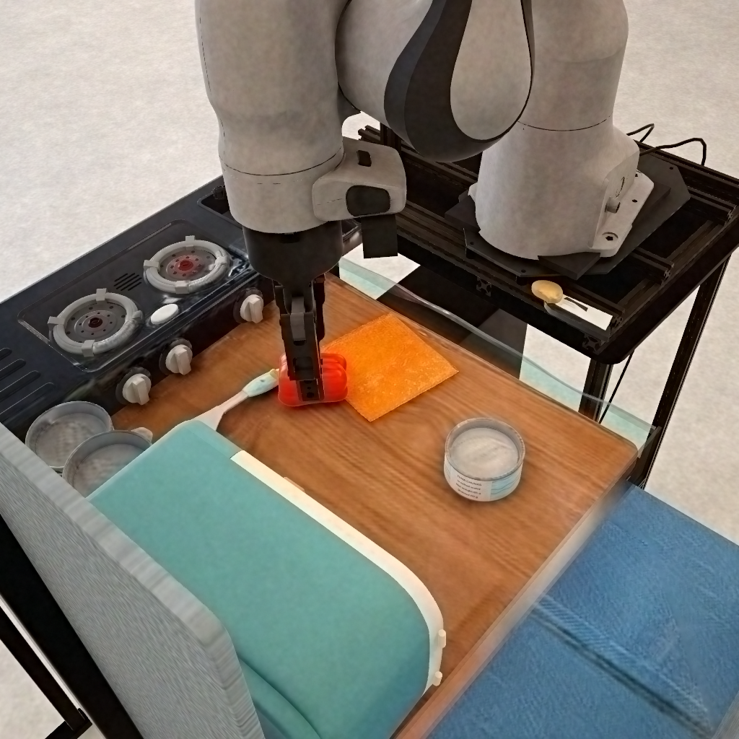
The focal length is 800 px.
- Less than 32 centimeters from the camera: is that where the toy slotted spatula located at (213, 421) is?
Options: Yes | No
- No
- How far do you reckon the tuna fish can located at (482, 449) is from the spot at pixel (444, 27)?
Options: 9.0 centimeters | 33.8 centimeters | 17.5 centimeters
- 33.8 centimeters
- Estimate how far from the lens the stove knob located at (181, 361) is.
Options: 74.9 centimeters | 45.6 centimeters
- 74.9 centimeters
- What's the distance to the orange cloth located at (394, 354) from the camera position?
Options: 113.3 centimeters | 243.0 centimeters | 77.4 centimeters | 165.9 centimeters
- 77.4 centimeters
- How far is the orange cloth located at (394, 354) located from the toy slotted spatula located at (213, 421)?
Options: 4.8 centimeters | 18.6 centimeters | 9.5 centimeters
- 18.6 centimeters
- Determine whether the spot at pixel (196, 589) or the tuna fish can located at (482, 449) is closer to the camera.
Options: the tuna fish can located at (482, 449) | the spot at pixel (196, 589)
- the spot at pixel (196, 589)
